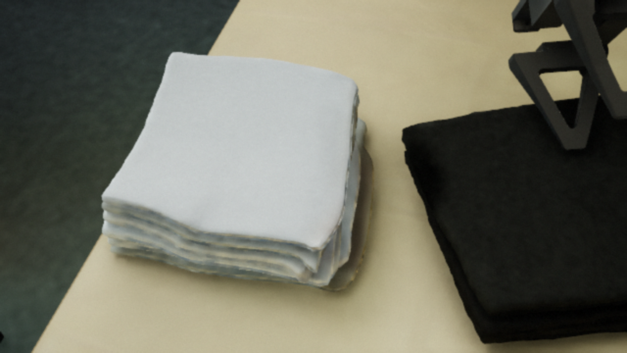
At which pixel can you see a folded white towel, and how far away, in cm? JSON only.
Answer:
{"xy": [252, 167], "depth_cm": 52.6}

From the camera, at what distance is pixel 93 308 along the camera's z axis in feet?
1.760

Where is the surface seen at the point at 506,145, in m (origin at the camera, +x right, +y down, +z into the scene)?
(0.136, -0.022, 0.560)

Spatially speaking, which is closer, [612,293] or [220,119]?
[612,293]

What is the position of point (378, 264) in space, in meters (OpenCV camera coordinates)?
(0.045, 0.061, 0.549)

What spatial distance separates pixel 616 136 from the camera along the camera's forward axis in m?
0.560

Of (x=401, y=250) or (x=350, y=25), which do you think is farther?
(x=350, y=25)

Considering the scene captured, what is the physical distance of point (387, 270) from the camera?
0.546 m

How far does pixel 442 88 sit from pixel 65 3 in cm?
155.6

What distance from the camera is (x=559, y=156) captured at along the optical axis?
1.804 feet

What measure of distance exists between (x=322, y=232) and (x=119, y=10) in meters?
1.616

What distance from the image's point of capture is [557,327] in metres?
0.484

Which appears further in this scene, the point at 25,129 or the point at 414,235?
the point at 25,129

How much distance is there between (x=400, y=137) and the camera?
62.6 centimetres

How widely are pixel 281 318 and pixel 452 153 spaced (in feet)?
0.544

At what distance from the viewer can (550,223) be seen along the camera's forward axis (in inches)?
20.19

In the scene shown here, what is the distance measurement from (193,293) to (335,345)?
0.105 m

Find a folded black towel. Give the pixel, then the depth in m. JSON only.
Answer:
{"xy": [584, 314], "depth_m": 0.479}

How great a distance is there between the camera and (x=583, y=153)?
1.808 feet
